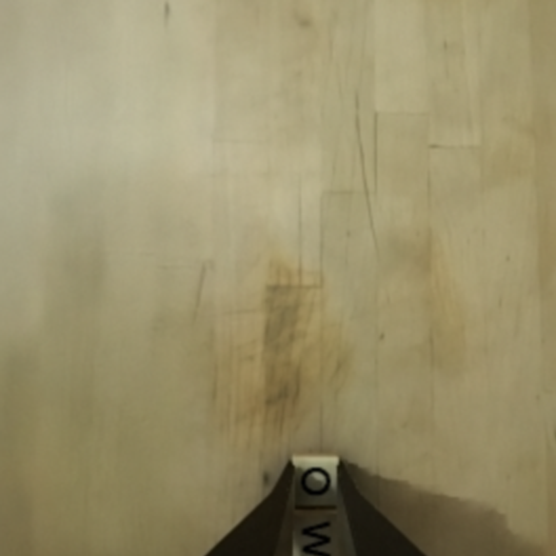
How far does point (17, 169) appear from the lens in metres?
0.201

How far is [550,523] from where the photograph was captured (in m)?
0.191

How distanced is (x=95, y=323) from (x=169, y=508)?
0.081m

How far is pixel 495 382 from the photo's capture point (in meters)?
0.190

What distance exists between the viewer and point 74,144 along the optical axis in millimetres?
199

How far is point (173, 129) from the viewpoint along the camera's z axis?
7.70 inches

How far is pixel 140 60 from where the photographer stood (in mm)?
195

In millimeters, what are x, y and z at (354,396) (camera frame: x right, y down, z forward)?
(34, 48, 195)

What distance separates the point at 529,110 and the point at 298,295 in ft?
0.428

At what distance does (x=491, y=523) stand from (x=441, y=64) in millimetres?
195

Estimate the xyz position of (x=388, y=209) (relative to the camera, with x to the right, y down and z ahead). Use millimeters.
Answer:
(49, -31, 190)

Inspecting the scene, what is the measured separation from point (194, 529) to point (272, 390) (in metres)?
0.063

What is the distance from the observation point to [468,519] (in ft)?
0.634

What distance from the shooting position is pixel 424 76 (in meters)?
0.186

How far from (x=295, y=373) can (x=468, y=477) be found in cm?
8.3

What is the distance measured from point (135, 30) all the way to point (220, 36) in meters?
0.037

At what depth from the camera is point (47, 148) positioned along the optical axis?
0.656 ft

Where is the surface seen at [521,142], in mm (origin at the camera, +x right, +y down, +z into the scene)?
(108, -60, 185)
